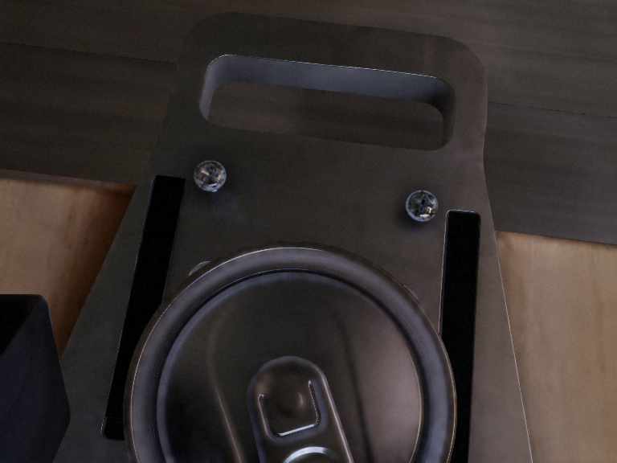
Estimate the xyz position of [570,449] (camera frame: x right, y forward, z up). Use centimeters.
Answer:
(9.6, 25.2, -8.0)

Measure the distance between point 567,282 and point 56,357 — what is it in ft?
0.745

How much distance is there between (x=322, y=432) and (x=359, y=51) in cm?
20.3

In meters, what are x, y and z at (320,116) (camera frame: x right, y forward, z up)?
(0.020, 1.110, 0.185)

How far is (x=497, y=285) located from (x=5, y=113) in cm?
103.9

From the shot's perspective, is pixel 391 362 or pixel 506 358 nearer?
pixel 391 362

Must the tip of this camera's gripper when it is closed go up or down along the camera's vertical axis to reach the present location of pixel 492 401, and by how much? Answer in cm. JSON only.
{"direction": "down", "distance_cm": 4.9}

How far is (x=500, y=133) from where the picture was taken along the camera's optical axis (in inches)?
43.54

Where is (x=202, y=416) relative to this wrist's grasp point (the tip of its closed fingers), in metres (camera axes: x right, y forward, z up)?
(-0.027, 0.005, -0.019)

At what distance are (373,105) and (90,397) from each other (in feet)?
3.077

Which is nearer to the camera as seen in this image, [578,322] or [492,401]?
[492,401]

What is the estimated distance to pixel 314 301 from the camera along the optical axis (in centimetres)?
11.3

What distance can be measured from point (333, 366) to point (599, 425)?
0.186 metres

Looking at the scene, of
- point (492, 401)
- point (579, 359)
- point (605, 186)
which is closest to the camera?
point (492, 401)

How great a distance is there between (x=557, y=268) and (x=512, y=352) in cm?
5.0

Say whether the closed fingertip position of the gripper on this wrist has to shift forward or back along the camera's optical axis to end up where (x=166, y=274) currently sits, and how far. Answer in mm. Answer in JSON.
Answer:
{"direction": "forward", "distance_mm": 146}

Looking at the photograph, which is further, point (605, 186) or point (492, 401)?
point (605, 186)

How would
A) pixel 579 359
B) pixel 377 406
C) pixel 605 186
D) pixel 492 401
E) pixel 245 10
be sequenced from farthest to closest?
pixel 245 10 > pixel 605 186 > pixel 579 359 > pixel 492 401 > pixel 377 406

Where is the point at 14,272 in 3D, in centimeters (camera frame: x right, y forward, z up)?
(-11.5, 26.9, -1.6)

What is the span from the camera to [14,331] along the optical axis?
76mm

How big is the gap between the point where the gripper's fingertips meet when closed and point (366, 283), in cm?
1.3

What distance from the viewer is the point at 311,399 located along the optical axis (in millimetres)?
107

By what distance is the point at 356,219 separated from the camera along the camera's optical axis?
0.257 m

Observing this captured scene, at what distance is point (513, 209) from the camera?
1.066 metres

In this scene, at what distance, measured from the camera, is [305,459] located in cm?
10.4

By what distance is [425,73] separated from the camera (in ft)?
0.906

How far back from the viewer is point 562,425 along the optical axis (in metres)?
0.255
